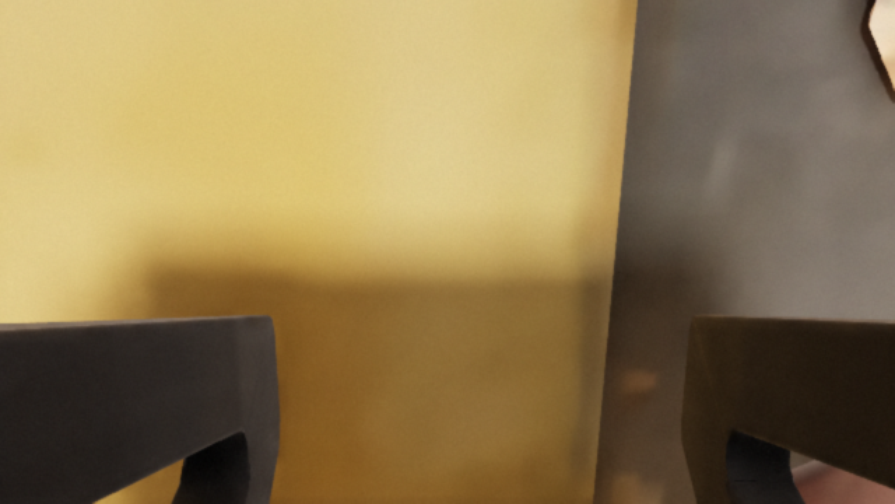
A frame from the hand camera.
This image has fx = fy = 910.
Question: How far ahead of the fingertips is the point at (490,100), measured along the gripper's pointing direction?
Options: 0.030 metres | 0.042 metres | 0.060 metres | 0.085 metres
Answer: 0.042 metres

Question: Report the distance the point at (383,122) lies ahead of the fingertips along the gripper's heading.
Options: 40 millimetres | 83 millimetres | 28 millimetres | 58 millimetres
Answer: 40 millimetres

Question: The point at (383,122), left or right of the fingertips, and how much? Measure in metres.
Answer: 0.012 metres to the left

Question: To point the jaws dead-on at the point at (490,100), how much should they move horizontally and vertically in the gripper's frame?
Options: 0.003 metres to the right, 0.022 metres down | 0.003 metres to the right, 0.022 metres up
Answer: 0.003 metres to the right, 0.022 metres up

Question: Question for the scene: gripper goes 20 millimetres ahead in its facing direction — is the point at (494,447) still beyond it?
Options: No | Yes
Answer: Yes

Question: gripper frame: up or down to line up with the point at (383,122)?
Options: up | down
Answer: up

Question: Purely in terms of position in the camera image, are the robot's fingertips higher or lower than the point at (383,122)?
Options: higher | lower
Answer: lower

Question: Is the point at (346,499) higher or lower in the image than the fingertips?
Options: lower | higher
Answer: lower

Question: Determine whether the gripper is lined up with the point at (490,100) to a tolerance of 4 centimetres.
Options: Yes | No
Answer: Yes

